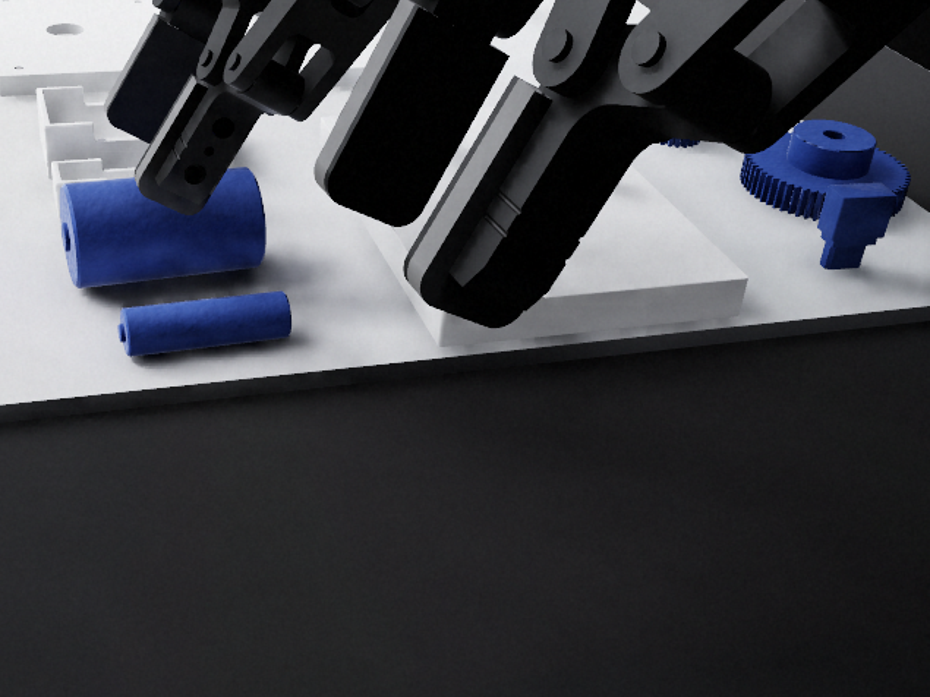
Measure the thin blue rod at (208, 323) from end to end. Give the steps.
Actual span ≈ 5.1 cm
Edge pixels: (118, 333), (291, 314)
Span in pixels = √((291 − 118)² + (333 − 314)²) = 174 px
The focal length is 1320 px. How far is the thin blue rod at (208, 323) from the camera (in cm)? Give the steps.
Depth = focal length × actual span ÷ span in pixels = 1320 × 5.1 ÷ 174 = 38.7 cm
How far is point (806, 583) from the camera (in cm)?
33.3
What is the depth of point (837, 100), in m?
0.617
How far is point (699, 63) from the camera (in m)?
0.174
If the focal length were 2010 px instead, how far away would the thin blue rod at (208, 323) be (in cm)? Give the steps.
Depth = focal length × actual span ÷ span in pixels = 2010 × 5.1 ÷ 174 = 58.9 cm
